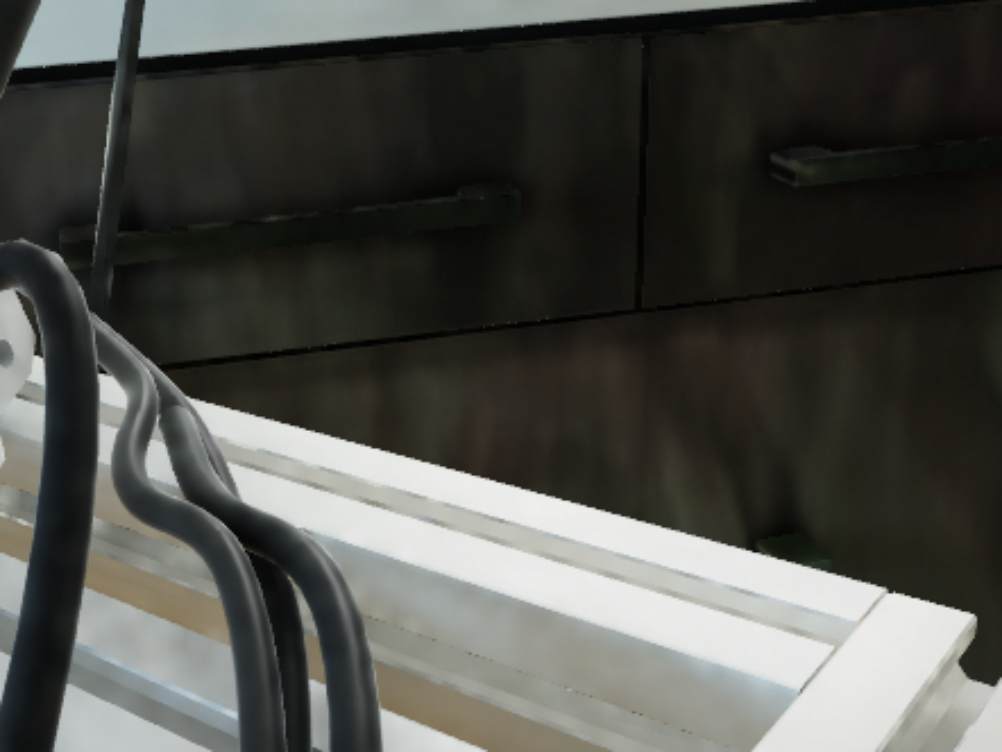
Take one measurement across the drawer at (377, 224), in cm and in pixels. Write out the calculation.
True span ~ 14.0 cm
Endpoints: (363, 54), (387, 337)
Span in pixels = sqrt((387 - 363)**2 + (337 - 54)**2) = 284 px
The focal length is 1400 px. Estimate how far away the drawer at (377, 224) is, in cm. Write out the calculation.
Depth = focal length * true span / span in pixels = 1400 * 14.0 / 284 = 69.0 cm
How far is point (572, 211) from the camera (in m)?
0.705
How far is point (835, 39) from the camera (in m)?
0.695
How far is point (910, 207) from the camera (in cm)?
74.2
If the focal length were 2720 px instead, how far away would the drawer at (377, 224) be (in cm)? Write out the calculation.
Depth = focal length * true span / span in pixels = 2720 * 14.0 / 284 = 134.1 cm
